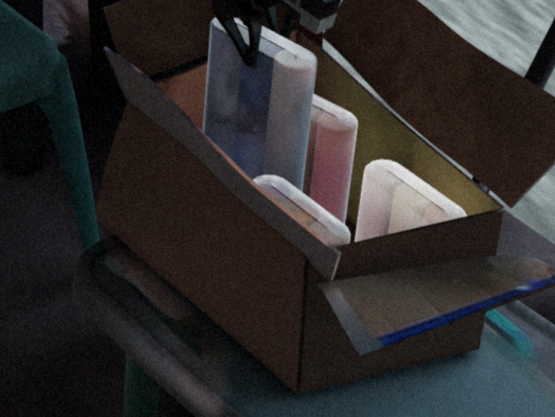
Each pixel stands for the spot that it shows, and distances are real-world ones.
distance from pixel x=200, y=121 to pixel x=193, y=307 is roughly 0.25m
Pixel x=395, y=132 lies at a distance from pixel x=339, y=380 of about 0.31m.
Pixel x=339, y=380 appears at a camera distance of 1.93m.
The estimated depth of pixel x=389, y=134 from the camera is 2.01m.
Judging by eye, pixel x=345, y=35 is 2.09m from the camera.
